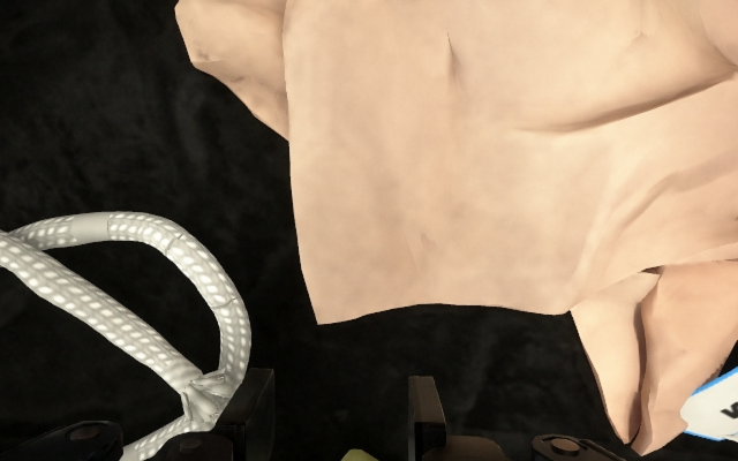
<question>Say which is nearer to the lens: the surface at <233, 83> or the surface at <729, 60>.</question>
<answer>the surface at <729, 60></answer>
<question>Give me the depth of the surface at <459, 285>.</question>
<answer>20.3 centimeters</answer>
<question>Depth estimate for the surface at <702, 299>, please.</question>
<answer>18.3 centimeters</answer>
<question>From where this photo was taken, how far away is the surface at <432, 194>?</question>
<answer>20.2 centimeters</answer>
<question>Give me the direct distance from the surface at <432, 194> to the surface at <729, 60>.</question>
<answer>11.2 centimeters</answer>
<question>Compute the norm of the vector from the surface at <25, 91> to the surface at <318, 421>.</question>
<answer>19.8 centimeters</answer>
